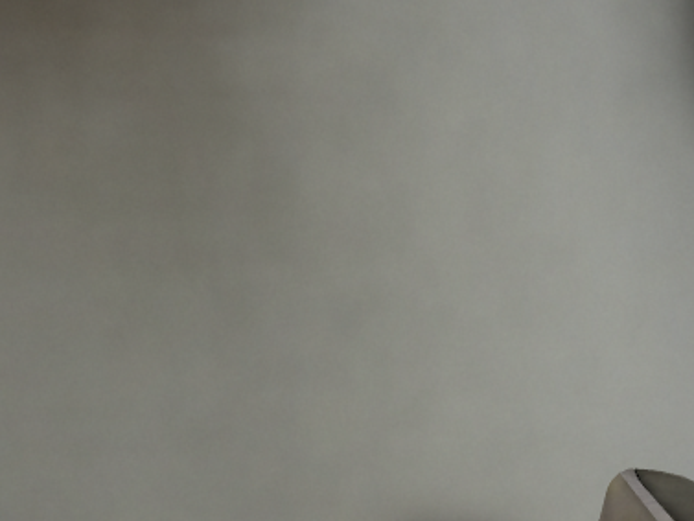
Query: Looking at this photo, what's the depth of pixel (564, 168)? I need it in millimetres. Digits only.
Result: 205
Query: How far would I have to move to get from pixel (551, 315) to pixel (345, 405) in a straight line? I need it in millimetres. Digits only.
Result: 35
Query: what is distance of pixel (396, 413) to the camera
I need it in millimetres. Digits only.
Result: 214
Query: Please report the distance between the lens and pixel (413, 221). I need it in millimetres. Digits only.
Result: 205
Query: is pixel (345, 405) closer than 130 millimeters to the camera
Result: Nope
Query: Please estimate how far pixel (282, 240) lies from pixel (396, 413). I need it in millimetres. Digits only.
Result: 34
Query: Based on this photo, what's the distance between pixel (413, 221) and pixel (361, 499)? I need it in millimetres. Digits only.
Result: 47
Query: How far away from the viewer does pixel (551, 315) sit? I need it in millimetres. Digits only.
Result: 211
